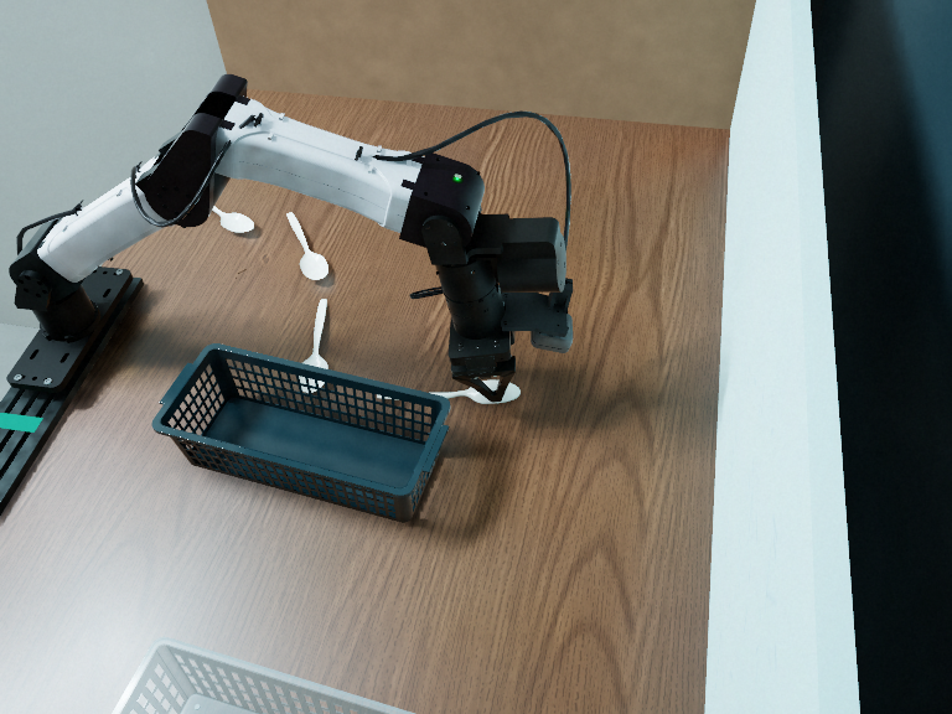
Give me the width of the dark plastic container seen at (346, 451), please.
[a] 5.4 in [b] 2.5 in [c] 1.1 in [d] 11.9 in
a

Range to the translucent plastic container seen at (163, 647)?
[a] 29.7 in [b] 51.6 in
a

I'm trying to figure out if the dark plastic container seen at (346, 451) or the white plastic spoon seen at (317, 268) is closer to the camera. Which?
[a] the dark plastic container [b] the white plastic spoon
a

